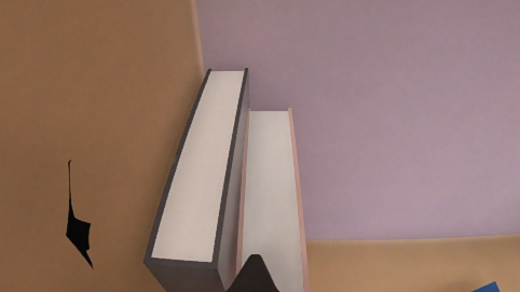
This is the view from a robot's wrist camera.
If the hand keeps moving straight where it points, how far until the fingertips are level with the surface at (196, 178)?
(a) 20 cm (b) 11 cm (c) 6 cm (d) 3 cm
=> (d)
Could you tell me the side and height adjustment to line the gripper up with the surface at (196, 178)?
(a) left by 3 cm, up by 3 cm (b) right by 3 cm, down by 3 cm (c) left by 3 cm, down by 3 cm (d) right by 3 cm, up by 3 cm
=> (a)
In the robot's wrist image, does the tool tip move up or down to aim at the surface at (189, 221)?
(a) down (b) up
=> (b)
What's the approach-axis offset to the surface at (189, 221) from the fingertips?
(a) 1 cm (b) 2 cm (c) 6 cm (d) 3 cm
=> (a)
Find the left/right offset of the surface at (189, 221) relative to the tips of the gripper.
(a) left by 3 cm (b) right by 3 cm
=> (a)
